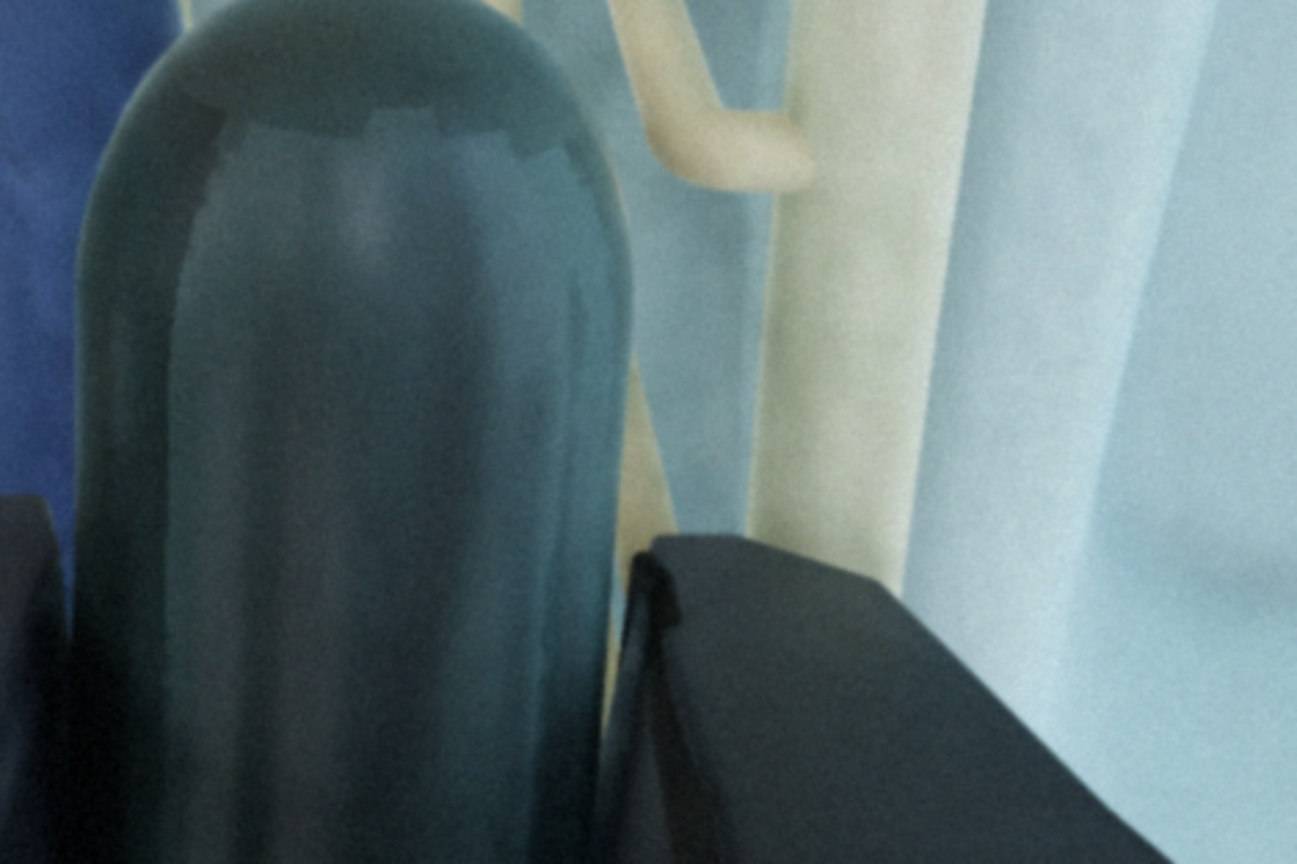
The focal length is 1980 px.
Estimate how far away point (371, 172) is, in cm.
6.8
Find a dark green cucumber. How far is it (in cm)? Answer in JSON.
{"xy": [299, 164], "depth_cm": 6.8}
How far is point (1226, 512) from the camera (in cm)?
16.2
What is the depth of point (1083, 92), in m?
0.087
